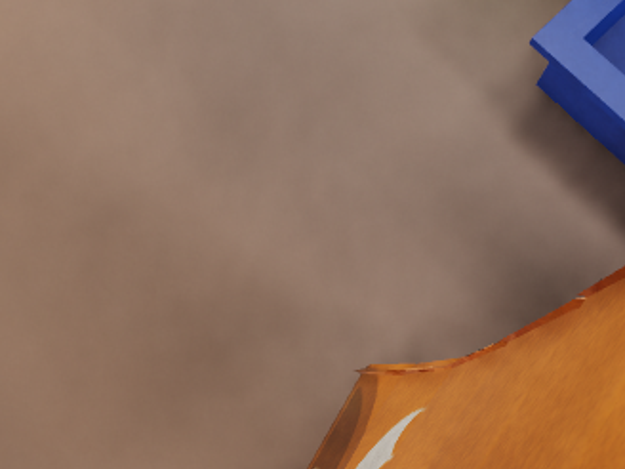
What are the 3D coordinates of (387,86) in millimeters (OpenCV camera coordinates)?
(51, -100, 720)

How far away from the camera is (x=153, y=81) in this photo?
0.713 meters

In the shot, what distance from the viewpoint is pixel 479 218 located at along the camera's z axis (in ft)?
2.283

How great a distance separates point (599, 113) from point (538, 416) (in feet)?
1.492

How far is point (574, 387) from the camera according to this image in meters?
0.257

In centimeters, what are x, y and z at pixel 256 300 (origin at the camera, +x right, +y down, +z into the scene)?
(-3.7, 4.4, 67.2)

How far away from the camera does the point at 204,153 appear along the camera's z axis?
0.700 metres

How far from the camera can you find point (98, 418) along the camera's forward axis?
0.645m

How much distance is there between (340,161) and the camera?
0.703m

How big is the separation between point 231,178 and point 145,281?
0.091 meters

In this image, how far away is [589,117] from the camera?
0.702m

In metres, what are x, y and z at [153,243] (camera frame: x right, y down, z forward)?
(-0.107, 0.006, 0.680)

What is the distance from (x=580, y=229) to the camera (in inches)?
27.43

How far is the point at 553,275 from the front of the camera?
27.04 inches
